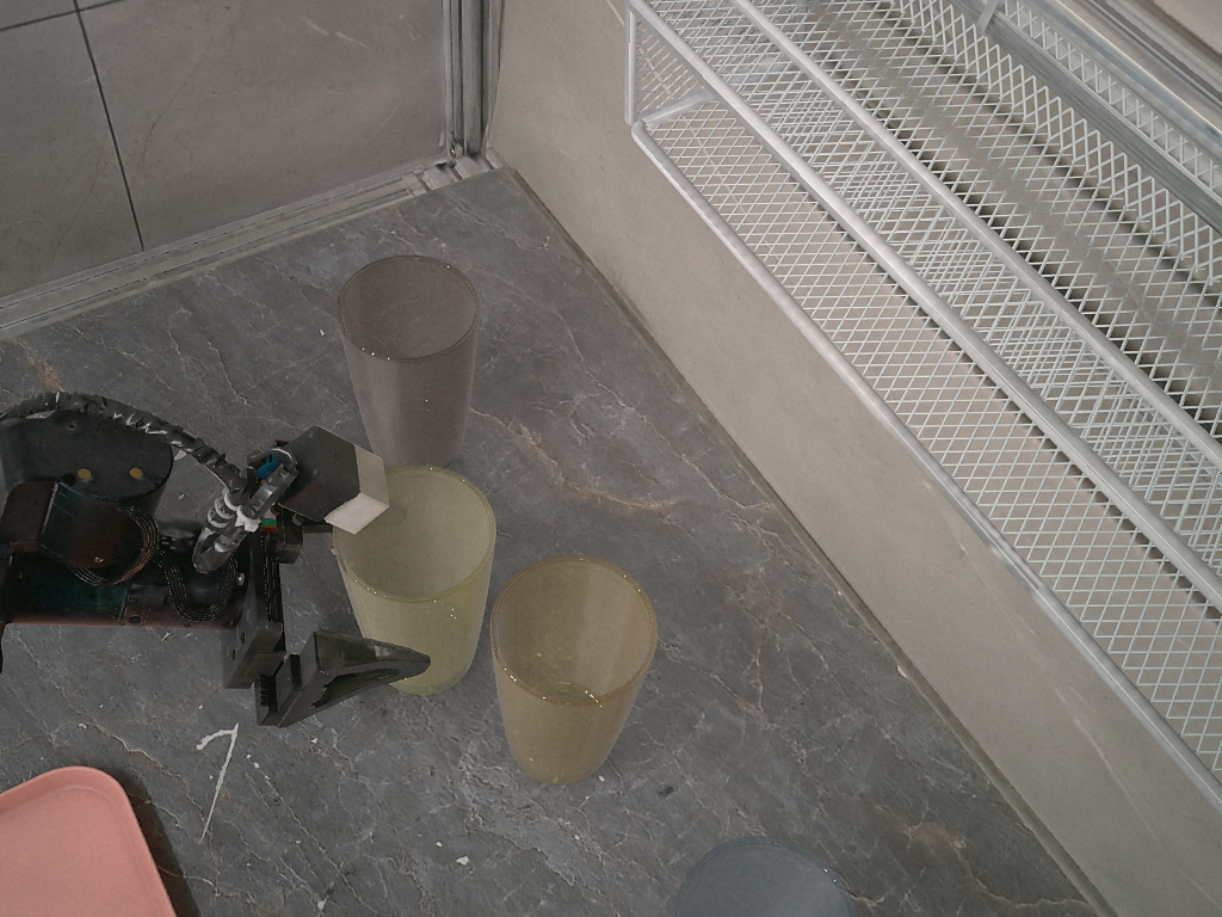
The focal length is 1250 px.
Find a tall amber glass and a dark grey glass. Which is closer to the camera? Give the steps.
Tall amber glass: at (571, 711), depth ≈ 61.1 cm
Dark grey glass: at (400, 315), depth ≈ 80.1 cm
Compare the depths: 61.1 < 80.1
Answer: tall amber glass
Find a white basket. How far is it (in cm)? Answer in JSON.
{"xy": [1029, 402], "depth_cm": 43.3}
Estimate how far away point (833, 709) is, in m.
0.766
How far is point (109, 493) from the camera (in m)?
0.547
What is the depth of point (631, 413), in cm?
88.6
